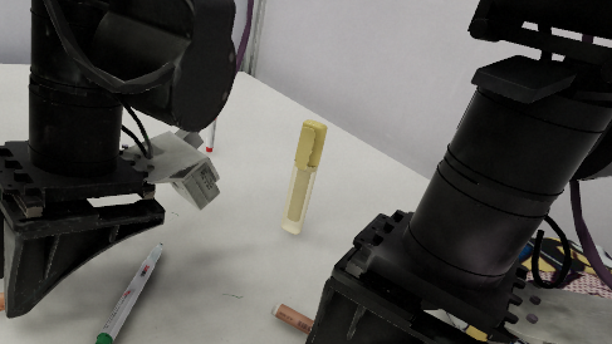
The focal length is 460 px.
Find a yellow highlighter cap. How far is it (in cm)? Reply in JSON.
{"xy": [308, 147], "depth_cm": 42.9}
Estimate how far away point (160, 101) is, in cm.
23.0
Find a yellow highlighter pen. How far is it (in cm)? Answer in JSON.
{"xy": [297, 210], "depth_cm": 46.5}
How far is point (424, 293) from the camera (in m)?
0.25
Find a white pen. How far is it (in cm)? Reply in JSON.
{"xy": [107, 338], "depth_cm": 31.0}
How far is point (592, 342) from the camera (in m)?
0.22
